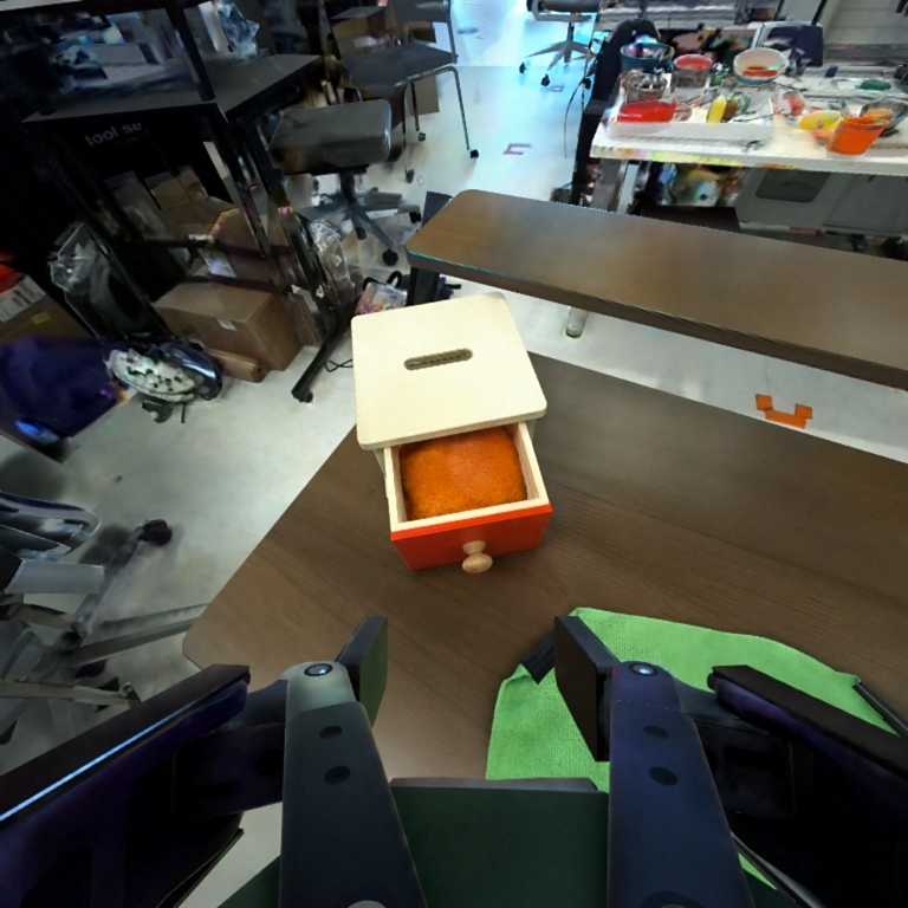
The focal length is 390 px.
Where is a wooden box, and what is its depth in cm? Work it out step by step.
Location: (484, 364)
Edge pixels: (373, 451), (535, 423)
Apparent size = √((535 − 373)² + (451 − 423)²) = 164 px
Actual size ≈ 13.4 cm
Distance from the camera = focal length × actual size ÷ apparent size = 390 × 13.4 ÷ 164 = 31.9 cm
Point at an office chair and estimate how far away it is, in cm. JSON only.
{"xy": [337, 146], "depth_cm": 149.1}
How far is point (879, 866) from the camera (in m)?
0.05
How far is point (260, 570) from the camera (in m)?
0.36
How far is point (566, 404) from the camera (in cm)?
43.9
